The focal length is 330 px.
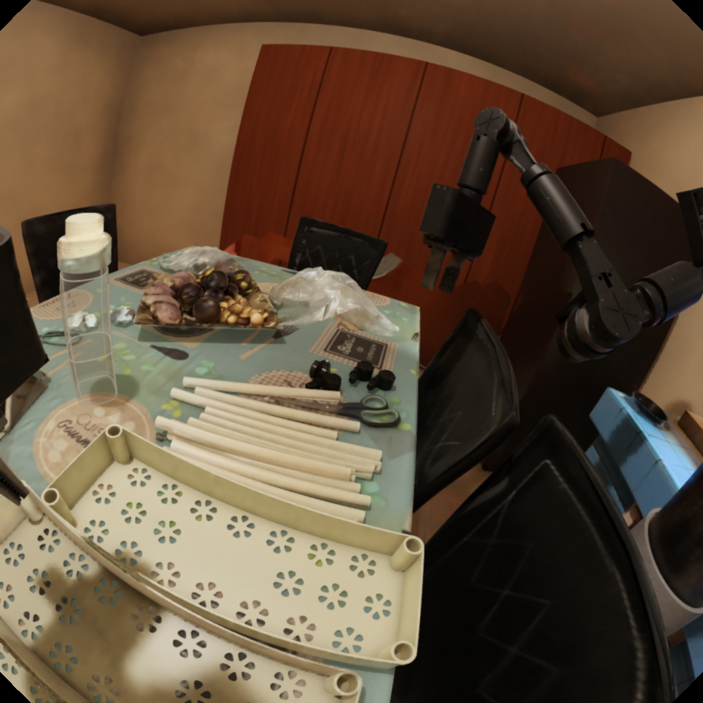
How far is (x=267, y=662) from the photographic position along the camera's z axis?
0.583 ft

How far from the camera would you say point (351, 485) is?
1.203 feet

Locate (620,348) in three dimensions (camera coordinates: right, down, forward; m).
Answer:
(1.163, -0.013, 1.081)

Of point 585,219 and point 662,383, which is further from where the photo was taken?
point 662,383

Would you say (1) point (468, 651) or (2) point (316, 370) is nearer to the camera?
(1) point (468, 651)

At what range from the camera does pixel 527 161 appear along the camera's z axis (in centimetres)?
39.3

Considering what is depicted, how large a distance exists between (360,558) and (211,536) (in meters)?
0.155

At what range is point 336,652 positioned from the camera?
171 mm

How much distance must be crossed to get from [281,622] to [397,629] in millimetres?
107

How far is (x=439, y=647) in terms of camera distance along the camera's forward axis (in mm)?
291

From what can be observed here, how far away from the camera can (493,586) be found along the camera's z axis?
282mm

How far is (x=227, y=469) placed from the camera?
0.346 m

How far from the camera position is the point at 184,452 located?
13.53 inches

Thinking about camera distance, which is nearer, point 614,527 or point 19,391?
point 614,527

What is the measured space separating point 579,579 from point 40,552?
0.513 m

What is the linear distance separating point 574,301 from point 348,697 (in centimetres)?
54.0

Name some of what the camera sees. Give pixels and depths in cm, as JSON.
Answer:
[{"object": "crumpled clear plastic wrap", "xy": [301, 295], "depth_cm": 70.0}, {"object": "cream tube", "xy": [331, 419], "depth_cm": 46.3}]

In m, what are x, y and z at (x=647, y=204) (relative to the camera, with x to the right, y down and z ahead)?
(1.157, -0.575, 0.813)
